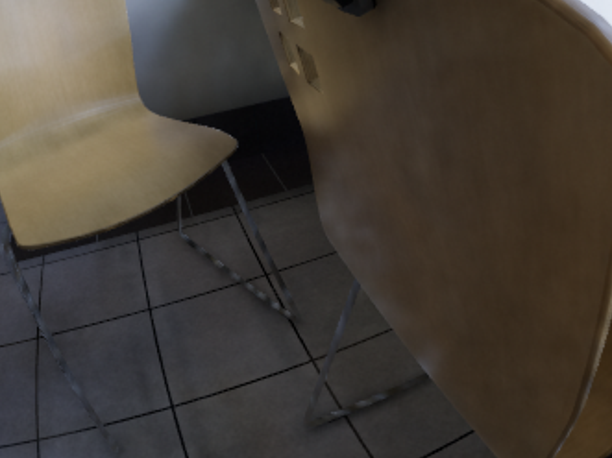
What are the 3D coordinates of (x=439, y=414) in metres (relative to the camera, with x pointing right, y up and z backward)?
(0.229, -0.351, -0.885)

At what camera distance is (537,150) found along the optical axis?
13.8cm

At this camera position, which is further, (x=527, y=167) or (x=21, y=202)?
(x=21, y=202)

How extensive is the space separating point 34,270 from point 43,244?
798 mm

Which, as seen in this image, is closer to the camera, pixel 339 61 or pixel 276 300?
pixel 339 61

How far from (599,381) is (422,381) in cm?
56.8

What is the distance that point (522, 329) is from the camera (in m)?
0.217

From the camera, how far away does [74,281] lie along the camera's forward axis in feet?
4.253

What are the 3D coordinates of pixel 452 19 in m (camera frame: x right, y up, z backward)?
(0.042, 0.061, -0.136)

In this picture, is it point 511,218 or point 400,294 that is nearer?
point 511,218

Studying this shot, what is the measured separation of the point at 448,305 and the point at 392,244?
5.0 cm

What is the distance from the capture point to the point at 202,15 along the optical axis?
145.9 cm

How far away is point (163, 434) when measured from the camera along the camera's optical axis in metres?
0.913

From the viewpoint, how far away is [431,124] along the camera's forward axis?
0.181m

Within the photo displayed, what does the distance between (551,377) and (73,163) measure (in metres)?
0.865

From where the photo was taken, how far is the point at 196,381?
101.6cm

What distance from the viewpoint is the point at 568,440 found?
14.76 inches
